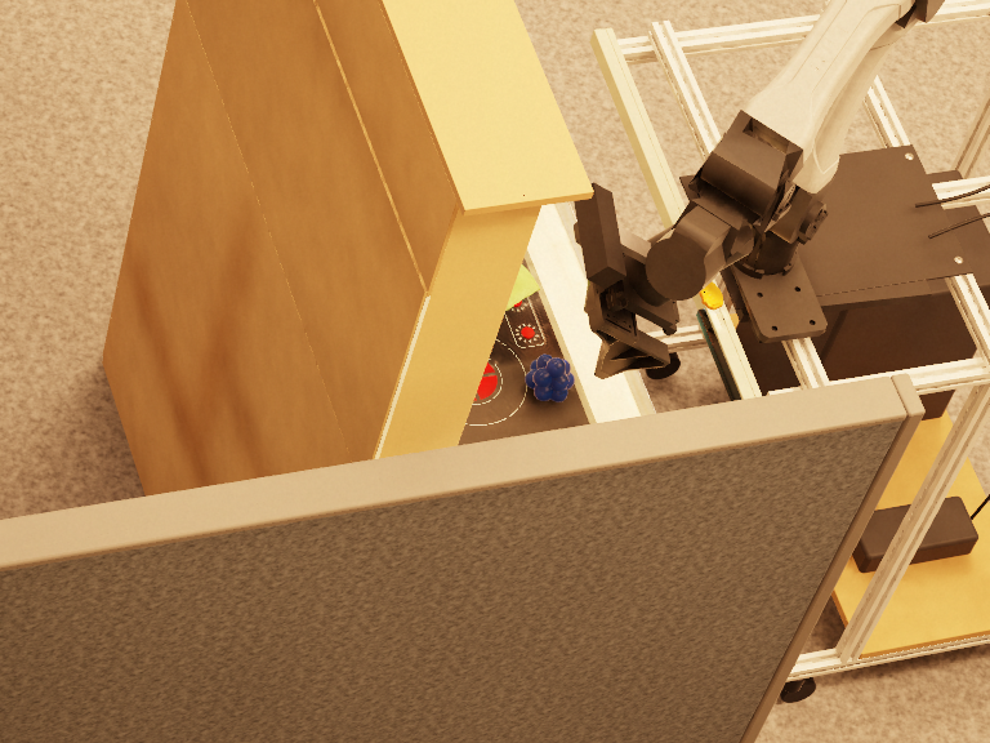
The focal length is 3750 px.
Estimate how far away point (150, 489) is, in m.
4.074
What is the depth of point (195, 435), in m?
3.872
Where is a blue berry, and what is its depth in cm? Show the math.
Position in the image: (544, 383)
Edges: (540, 401), (559, 358)
Size in the image = √((559 - 540)² + (401 - 358)²) = 47 px
Real size ≈ 4.4 cm
Distance from the camera = focal length × real size / size in the image = 3750 × 4.4 / 47 = 351.1 cm
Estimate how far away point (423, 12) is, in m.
3.144
